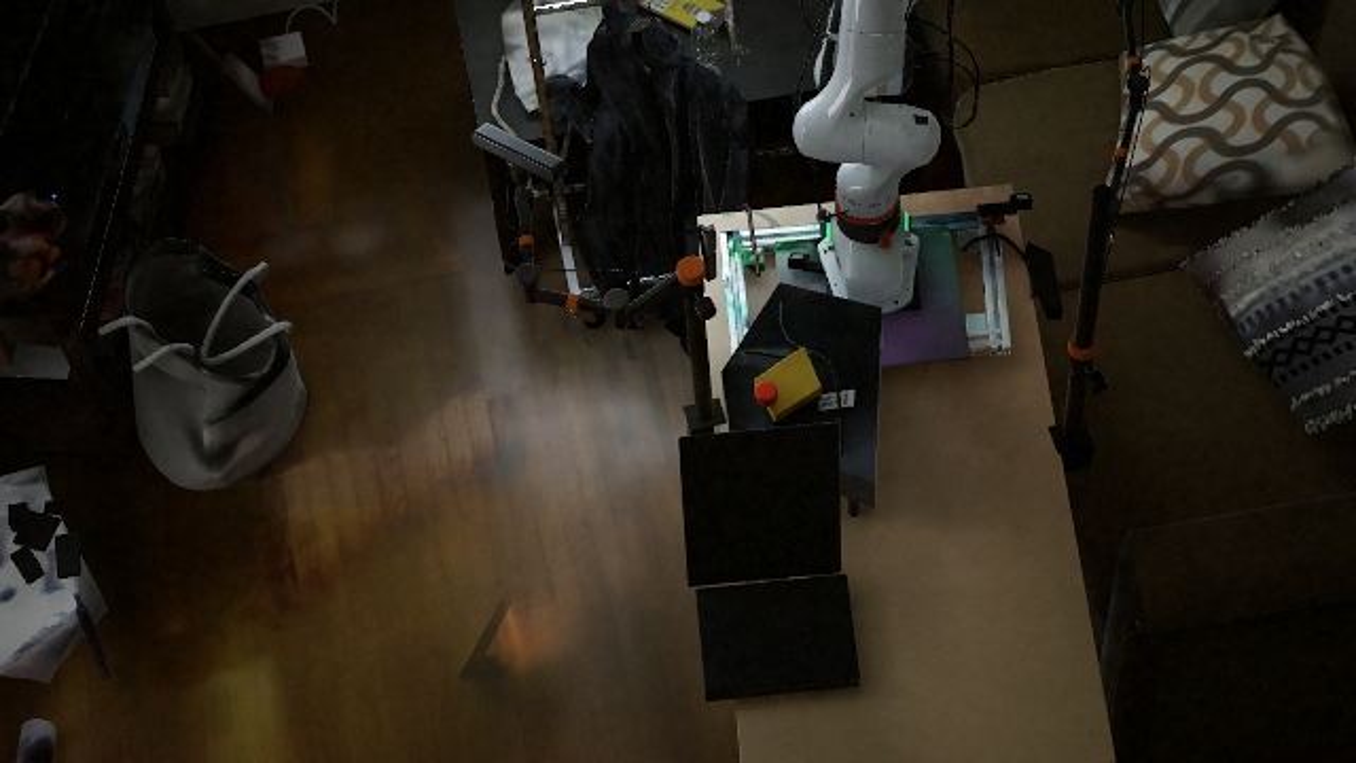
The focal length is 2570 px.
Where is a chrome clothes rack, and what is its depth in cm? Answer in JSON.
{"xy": [551, 143], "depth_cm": 534.1}
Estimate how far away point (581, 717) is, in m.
5.15
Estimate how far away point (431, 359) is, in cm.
564.5
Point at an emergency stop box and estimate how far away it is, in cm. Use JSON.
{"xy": [780, 393], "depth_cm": 443.7}
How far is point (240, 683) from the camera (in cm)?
523.4
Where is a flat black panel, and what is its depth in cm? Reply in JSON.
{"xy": [736, 537], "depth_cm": 435.1}
